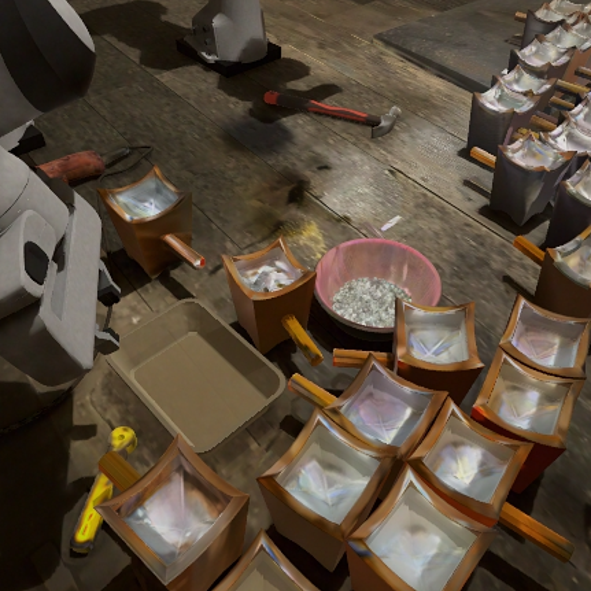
camera-to-brown square container seen at (458, 473) distance	535 mm
which farther the red electric drill seen at (85, 165) or the point at (126, 45)	the point at (126, 45)
the beige tray seen at (199, 396) compared to the dark square container seen at (576, 199), nearer	the beige tray
